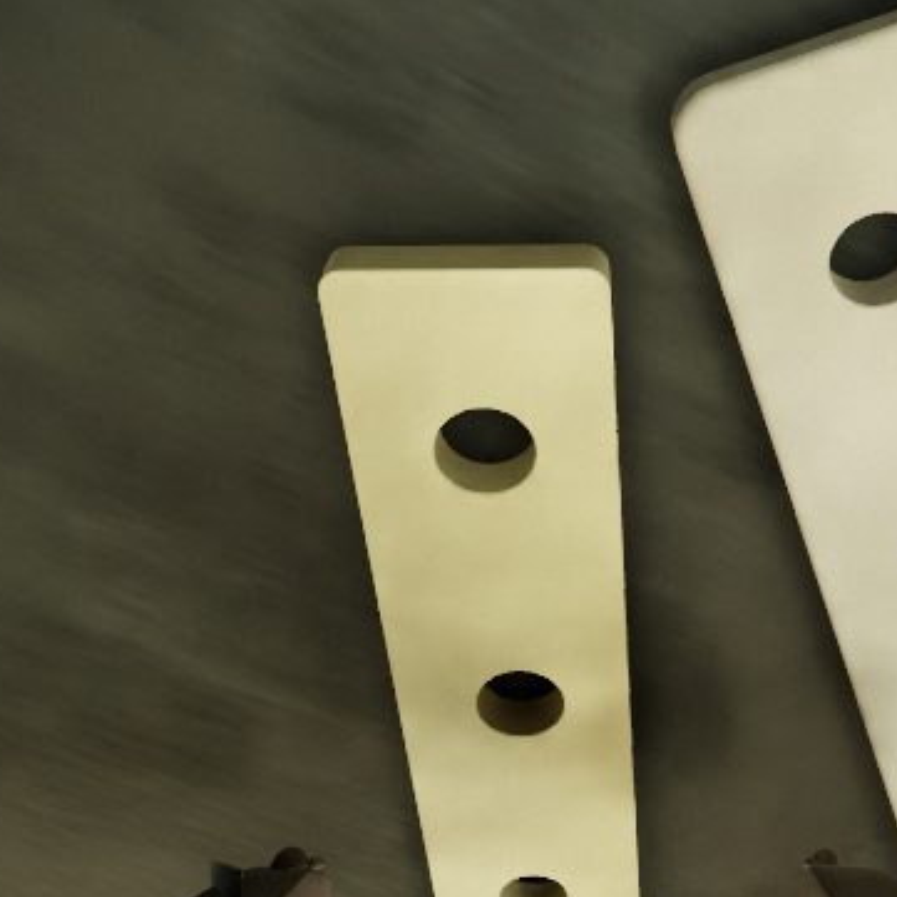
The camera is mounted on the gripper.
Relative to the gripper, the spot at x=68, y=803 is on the left.
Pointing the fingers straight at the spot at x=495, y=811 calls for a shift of 0.9 cm to the left and 0.5 cm up.
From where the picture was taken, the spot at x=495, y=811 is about 15.7 cm away.
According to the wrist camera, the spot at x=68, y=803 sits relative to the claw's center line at 0.2 cm up.
